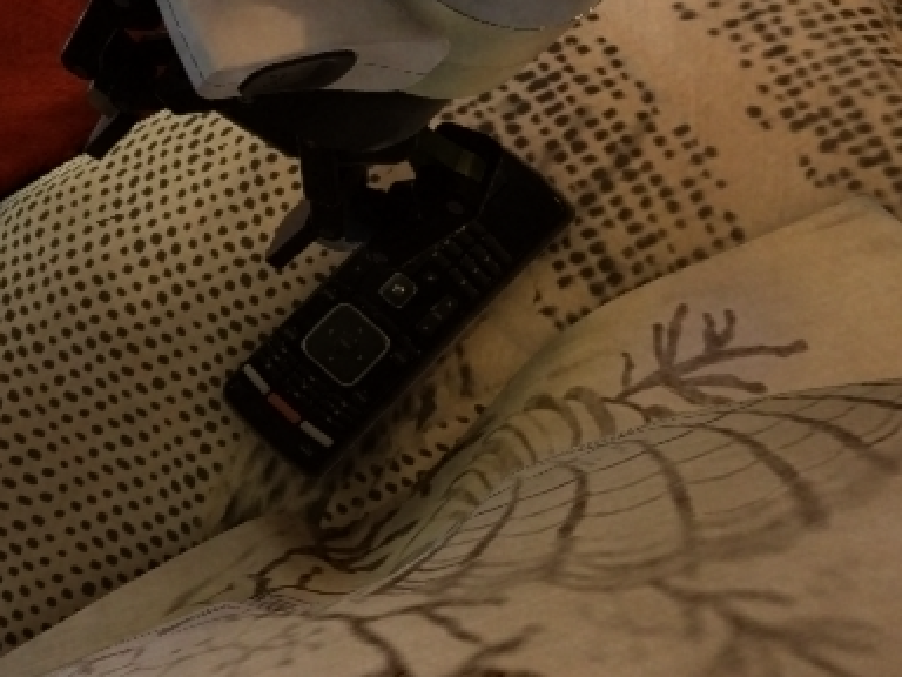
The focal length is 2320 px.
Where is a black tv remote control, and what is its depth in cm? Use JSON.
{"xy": [268, 400], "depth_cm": 87.7}
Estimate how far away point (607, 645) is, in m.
0.570
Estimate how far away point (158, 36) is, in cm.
78.0
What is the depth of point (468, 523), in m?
0.661
